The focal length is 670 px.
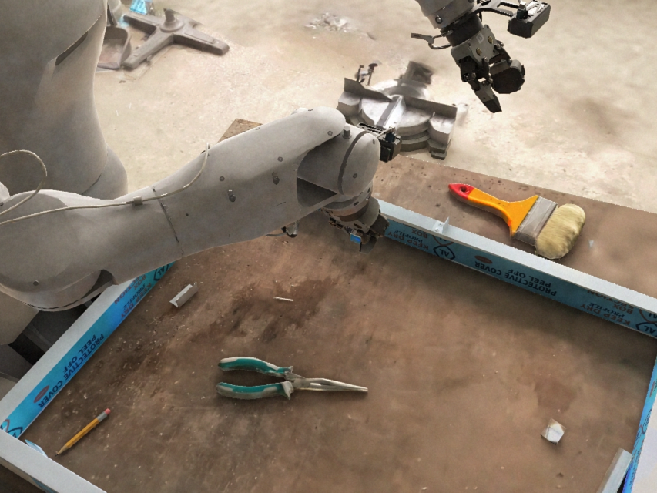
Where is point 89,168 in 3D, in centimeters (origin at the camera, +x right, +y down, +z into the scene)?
(-36.9, -12.1, 103.1)

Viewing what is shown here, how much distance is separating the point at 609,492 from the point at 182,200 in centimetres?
61.6

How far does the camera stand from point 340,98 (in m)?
2.54

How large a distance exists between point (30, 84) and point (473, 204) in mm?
699

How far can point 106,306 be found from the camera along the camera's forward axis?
0.95 meters

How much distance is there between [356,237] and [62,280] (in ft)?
1.51

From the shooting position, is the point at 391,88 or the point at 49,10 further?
the point at 391,88

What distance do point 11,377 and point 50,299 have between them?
947mm

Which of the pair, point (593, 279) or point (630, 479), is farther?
point (593, 279)

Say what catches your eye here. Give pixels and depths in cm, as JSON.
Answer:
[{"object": "teal long nose pliers", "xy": [281, 388], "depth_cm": 89.5}, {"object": "orange paint brush", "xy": [549, 225], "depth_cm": 106.5}]

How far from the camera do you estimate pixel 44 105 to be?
86.1 cm

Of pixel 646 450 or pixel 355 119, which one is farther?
pixel 355 119

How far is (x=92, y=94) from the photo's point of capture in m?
0.99

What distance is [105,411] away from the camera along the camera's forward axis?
0.89 metres

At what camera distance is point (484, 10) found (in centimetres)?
99.6

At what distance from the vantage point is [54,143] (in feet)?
3.09

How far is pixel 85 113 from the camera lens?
3.216ft

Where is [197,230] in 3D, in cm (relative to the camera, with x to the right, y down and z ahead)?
(-13.1, -1.6, 66.8)
